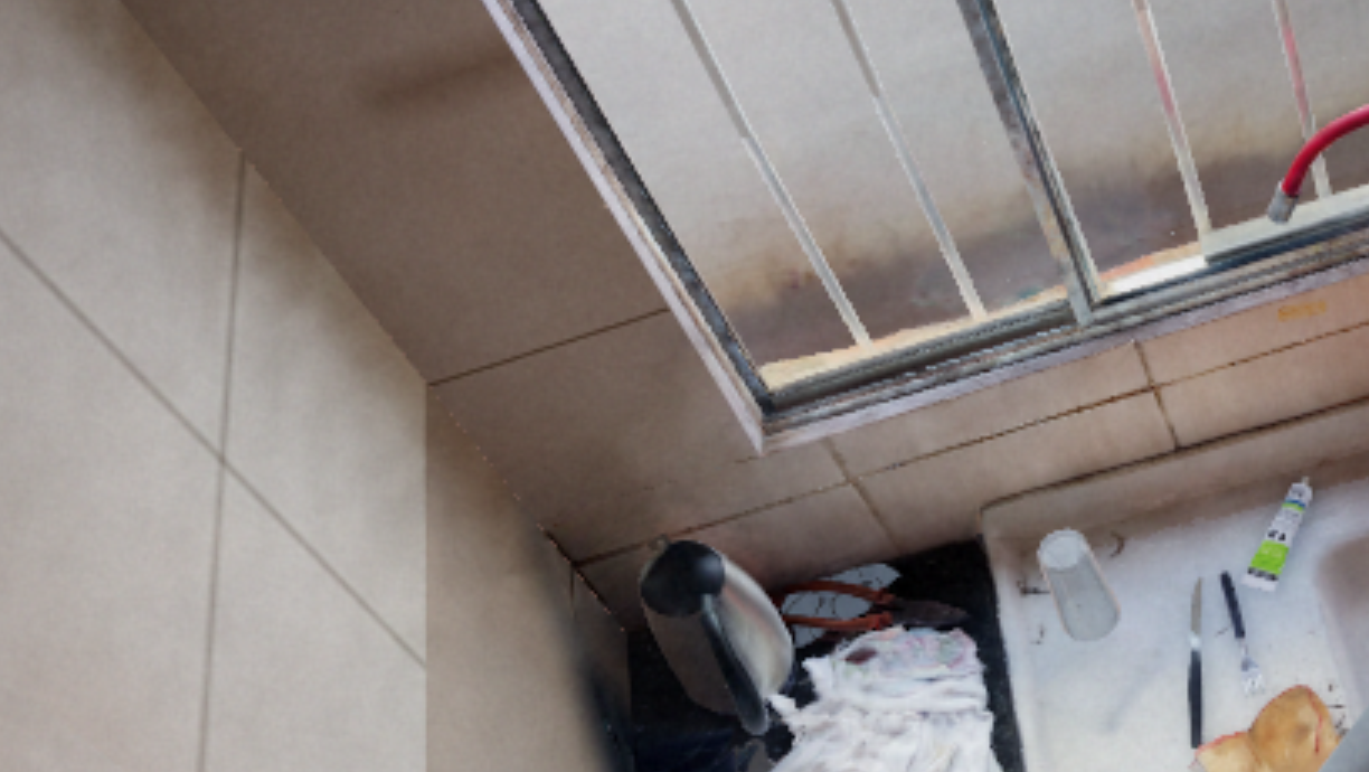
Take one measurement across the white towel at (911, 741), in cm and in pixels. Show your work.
Actual size ≈ 20.8 cm
Endpoints: (796, 737), (989, 745)
Size in pixels = √((989 − 796)² + (745 − 737)²) = 193 px
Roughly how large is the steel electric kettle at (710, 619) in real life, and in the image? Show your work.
Actual size ≈ 22.9 cm
Endpoints: (656, 537), (767, 704)
Size in pixels = √((767 − 656)² + (704 − 537)²) = 201 px
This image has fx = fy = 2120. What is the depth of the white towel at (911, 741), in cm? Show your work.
Depth = focal length × actual size / size in pixels = 2120 × 20.8 / 193 = 228.5 cm
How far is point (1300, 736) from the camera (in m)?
2.178
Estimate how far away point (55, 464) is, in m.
1.394
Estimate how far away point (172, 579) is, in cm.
150.1
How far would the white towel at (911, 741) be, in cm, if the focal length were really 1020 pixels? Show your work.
Depth = focal length × actual size / size in pixels = 1020 × 20.8 / 193 = 109.9 cm
